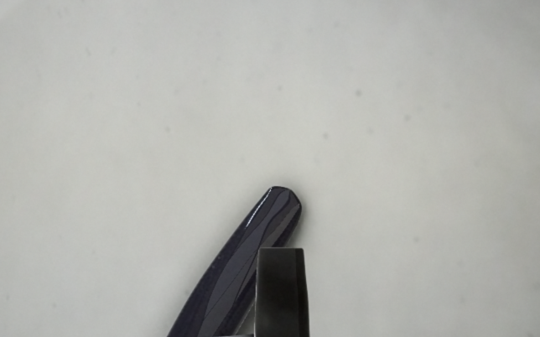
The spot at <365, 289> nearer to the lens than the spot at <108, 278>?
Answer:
yes
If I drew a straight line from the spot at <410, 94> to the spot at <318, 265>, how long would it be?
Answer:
55mm
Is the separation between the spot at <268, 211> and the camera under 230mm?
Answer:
no
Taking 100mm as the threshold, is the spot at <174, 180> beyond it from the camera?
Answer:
yes
